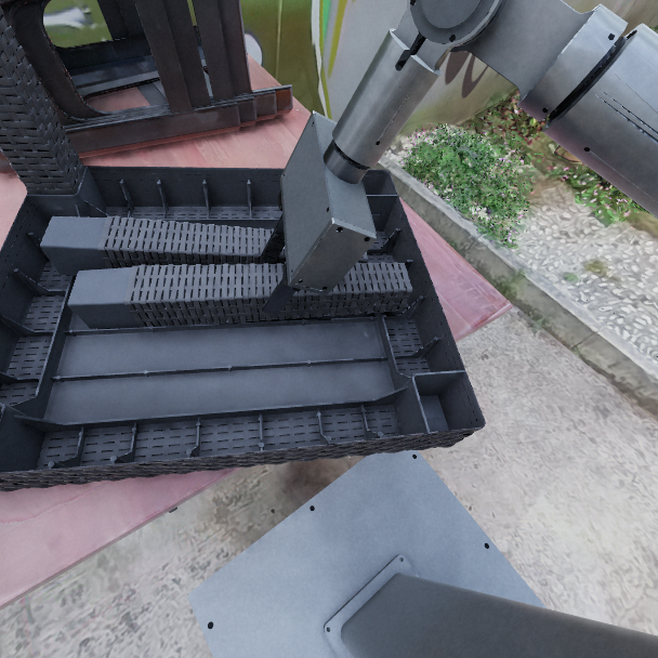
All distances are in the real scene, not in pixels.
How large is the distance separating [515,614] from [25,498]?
1.609 feet

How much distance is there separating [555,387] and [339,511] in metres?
1.158

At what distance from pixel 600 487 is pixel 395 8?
1956mm

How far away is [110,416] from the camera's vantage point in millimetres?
381

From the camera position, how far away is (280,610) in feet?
1.837

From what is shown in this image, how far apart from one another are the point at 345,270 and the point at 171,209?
16.61 inches

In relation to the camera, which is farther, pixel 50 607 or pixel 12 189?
pixel 50 607

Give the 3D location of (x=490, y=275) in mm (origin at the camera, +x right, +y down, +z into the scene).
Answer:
(725, -235, 1664)

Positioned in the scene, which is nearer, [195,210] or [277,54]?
[195,210]

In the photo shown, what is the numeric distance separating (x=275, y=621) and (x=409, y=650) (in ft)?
0.984

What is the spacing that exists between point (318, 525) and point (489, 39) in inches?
28.01

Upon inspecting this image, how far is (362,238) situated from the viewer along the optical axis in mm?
285

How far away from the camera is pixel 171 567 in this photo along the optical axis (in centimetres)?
88.0

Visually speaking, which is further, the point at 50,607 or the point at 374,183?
the point at 50,607

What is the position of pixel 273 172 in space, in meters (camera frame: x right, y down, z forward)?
(-0.101, -0.254, 0.567)

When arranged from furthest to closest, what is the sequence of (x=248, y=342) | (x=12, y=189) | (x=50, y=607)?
(x=50, y=607) > (x=12, y=189) > (x=248, y=342)

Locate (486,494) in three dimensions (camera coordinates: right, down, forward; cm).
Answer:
(49.3, 54.4, 113.4)

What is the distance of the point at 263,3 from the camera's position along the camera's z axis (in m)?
1.132

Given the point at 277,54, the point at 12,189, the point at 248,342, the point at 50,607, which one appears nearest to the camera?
the point at 248,342

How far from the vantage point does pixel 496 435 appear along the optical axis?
4.121ft

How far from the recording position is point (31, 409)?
34.8cm

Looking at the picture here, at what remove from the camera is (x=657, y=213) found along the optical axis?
278mm

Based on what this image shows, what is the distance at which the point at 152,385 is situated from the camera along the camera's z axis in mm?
409
